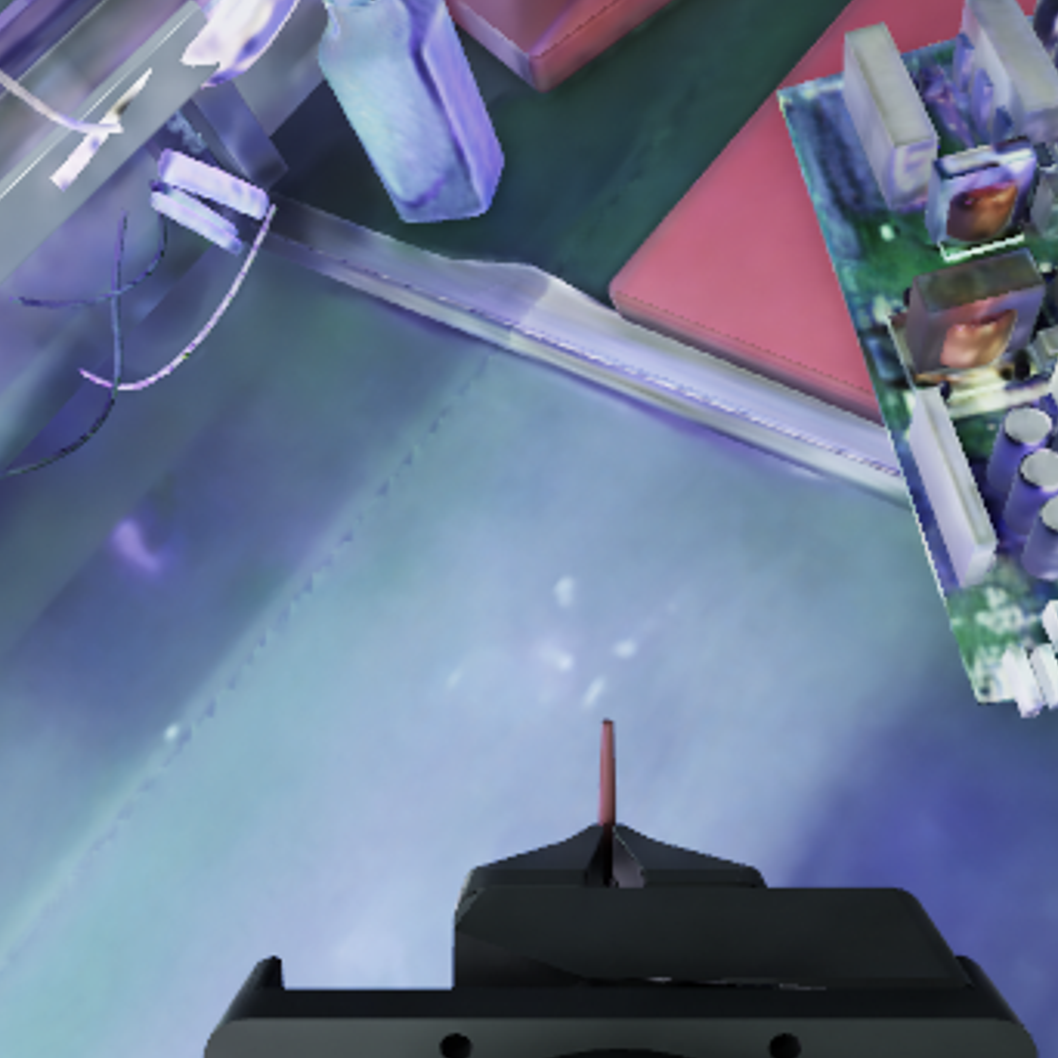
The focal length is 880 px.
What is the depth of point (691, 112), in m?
0.528
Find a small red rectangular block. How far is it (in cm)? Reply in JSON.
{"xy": [555, 13], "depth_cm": 56.4}
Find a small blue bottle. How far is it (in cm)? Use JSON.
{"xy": [425, 146], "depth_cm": 49.7}
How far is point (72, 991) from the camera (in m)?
0.392
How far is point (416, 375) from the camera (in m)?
0.495
